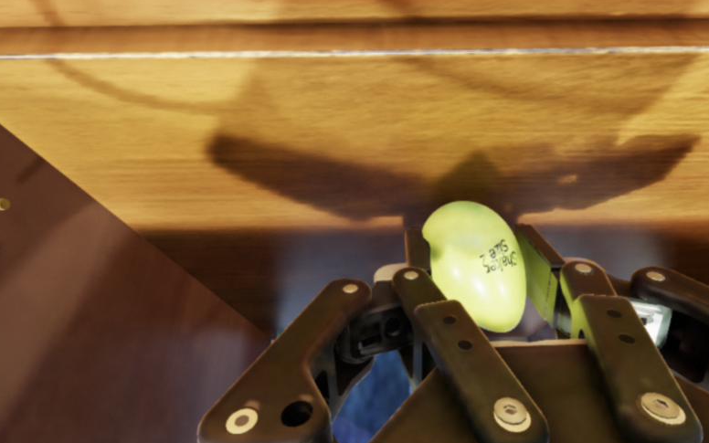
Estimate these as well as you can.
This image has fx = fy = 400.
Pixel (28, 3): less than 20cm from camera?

yep

